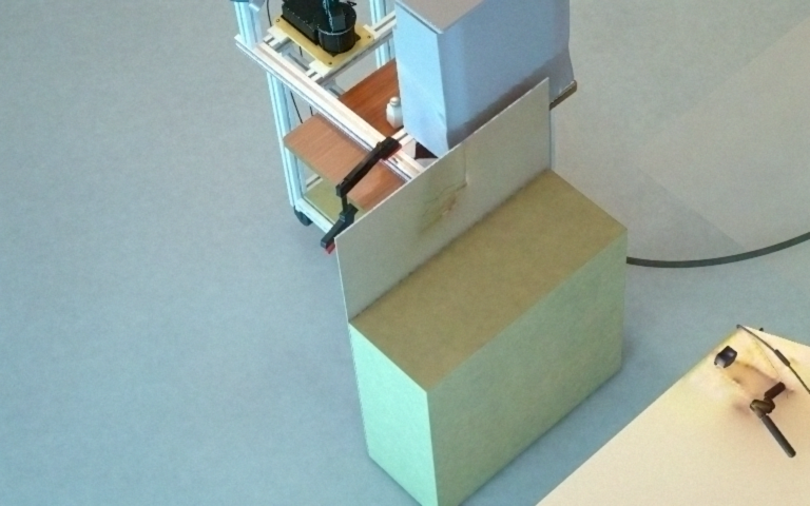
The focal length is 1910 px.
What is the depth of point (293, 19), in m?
4.501
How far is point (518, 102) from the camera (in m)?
4.209
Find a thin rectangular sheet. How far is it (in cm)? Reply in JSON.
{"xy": [485, 180], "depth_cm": 431.6}
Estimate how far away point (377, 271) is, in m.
4.217
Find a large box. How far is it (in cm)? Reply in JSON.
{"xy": [494, 311], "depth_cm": 424.9}
